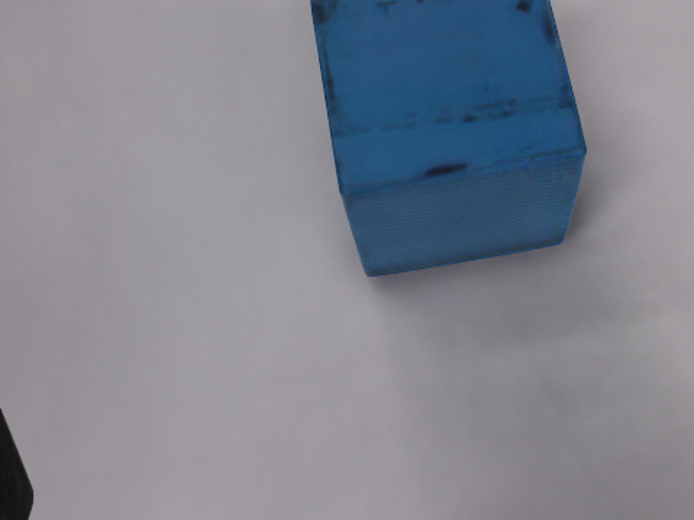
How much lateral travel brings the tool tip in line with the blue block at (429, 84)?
left by 1.1 centimetres
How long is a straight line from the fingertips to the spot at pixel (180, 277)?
15.7 centimetres
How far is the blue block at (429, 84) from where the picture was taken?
19.1 centimetres
